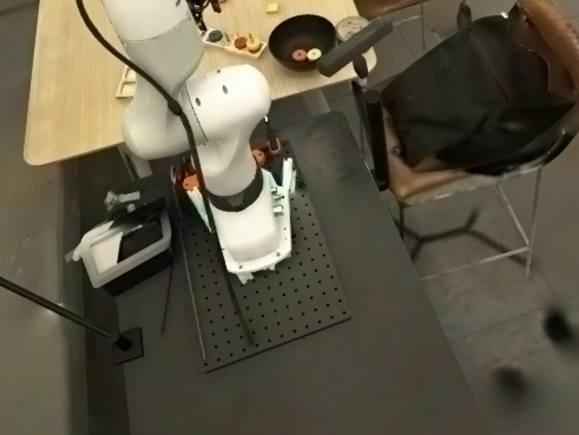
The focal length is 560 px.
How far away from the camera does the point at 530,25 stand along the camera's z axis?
55.09 inches

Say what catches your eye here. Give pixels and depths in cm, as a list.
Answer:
- black bowl (290, 35): 140.0 cm

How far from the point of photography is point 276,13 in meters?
1.48

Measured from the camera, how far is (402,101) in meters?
1.52

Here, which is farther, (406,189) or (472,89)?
(406,189)

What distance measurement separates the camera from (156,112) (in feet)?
2.83

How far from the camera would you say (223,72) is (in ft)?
2.96

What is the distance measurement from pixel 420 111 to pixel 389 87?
144 millimetres

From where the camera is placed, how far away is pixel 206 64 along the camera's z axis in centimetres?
144.1

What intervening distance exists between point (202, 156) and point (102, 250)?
349 mm

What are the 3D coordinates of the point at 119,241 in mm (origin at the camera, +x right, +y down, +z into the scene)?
(-354, 46, 1216)

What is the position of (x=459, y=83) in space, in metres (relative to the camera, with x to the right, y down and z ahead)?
(0.434, -0.341, 1.369)

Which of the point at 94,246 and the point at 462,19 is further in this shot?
the point at 462,19

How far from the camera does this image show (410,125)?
1.48 m

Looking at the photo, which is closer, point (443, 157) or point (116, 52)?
point (116, 52)

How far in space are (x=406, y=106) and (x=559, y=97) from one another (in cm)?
40.2

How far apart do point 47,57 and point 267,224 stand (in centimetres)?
91.4

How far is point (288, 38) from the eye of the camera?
55.10 inches
